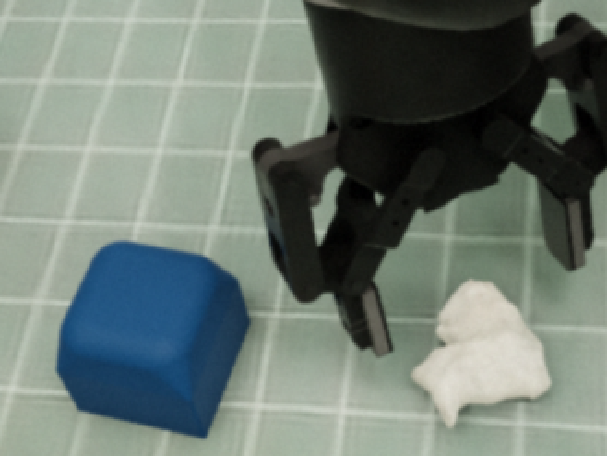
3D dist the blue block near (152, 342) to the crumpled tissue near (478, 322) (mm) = 142
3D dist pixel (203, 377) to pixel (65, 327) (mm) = 62
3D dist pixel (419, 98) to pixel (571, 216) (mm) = 115
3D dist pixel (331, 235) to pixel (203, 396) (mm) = 109
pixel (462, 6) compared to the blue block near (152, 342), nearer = pixel (462, 6)
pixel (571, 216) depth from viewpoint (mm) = 487
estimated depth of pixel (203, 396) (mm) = 537
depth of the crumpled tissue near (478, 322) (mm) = 543
